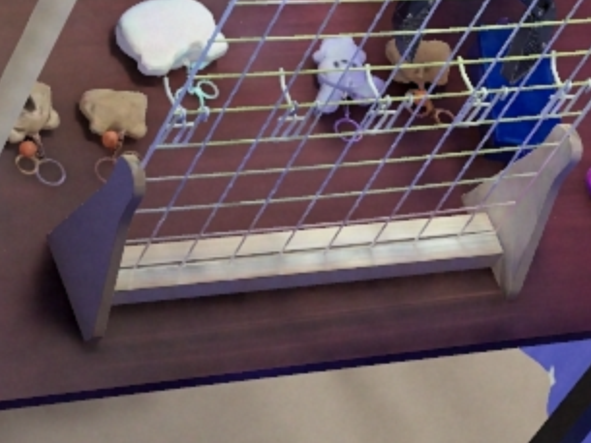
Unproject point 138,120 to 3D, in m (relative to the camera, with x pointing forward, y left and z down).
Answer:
(3.058, 0.149, -0.096)

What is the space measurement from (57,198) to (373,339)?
32.7cm

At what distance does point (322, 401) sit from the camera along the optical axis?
3926 mm

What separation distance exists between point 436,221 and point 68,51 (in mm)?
393

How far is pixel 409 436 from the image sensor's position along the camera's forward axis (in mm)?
3943

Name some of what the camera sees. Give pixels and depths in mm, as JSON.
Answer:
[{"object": "white plush keychain", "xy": [148, 26], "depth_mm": 3108}, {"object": "beige plush keychain", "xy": [95, 105], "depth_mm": 3043}, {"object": "white wire grid display rack", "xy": [278, 260], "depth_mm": 3009}]

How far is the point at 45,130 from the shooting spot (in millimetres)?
3040

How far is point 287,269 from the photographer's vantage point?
3.007m

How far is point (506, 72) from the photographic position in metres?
3.100

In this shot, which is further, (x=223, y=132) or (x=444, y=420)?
(x=444, y=420)

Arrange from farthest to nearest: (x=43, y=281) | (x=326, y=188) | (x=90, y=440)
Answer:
(x=90, y=440) → (x=326, y=188) → (x=43, y=281)

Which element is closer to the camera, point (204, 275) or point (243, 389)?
point (204, 275)

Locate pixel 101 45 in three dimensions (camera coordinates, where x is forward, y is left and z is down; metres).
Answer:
(3.126, 0.189, -0.172)

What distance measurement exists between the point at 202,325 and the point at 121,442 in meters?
0.834

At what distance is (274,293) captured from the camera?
3.027 metres

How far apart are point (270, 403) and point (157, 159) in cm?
87.8

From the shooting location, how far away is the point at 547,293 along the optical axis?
315.1 centimetres

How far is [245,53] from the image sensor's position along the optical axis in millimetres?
3188
